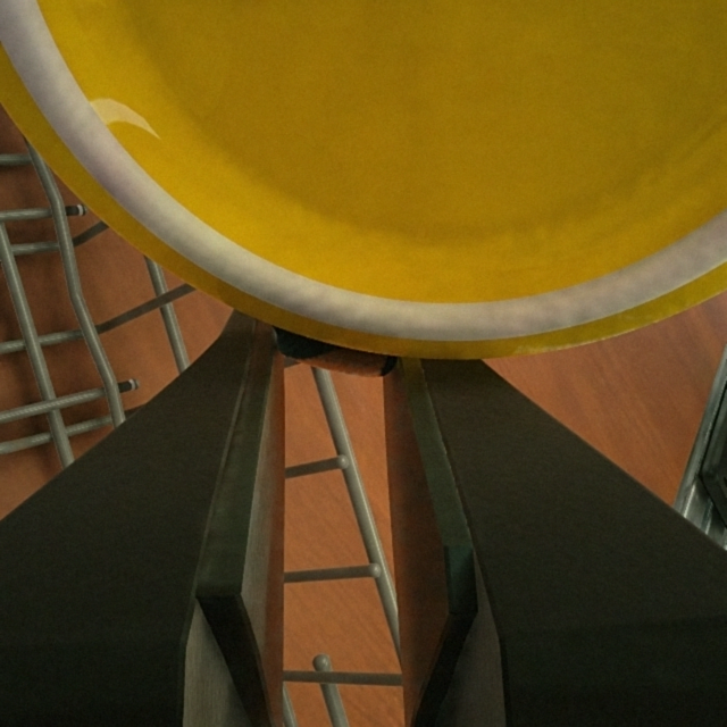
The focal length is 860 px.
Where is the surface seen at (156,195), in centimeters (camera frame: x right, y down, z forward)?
(-1.8, -1.4, 7.3)

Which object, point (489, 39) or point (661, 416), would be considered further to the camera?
point (661, 416)

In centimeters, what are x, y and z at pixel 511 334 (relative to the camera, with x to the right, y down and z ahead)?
(1.4, -0.3, 7.9)

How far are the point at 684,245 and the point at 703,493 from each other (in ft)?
1.973

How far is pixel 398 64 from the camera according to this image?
0.067m

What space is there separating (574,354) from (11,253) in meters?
0.346

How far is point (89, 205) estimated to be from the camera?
0.078 m

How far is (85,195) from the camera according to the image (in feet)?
0.253

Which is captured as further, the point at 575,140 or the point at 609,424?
the point at 609,424

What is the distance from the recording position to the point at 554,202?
0.243ft

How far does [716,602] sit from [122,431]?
50 mm

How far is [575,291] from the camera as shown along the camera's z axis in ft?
0.248

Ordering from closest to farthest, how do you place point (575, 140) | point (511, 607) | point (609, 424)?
point (511, 607) → point (575, 140) → point (609, 424)

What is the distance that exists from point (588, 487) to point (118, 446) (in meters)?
0.038

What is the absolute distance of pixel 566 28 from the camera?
64 mm

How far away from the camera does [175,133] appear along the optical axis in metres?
0.073

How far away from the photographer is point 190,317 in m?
0.313
